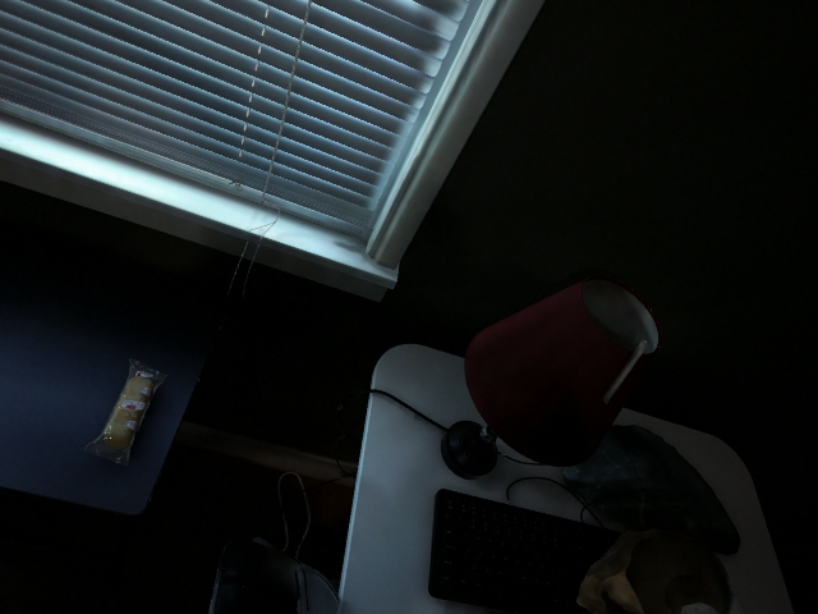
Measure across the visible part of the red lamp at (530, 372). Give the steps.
Actual size ≈ 18.9 cm
Edge pixels: (473, 337), (612, 423)
Size in the image = √((612 - 473)² + (423 - 337)²) = 163 px
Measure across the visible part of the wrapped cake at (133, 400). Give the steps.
Actual size ≈ 13.7 cm
Edge pixels: (105, 457), (150, 367)
Size in the image = √((150 - 105)² + (457 - 367)²) = 101 px
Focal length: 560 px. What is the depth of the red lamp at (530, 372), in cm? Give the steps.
Depth = focal length × actual size / size in the image = 560 × 18.9 / 163 = 64.9 cm
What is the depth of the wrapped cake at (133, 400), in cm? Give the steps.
Depth = focal length × actual size / size in the image = 560 × 13.7 / 101 = 76.0 cm
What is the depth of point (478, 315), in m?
0.952
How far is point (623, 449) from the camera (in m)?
0.960
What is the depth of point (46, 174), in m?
0.769
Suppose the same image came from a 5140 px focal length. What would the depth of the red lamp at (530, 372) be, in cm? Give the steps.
Depth = focal length × actual size / size in the image = 5140 × 18.9 / 163 = 596.0 cm
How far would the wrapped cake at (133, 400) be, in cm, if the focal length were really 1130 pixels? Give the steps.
Depth = focal length × actual size / size in the image = 1130 × 13.7 / 101 = 153.3 cm
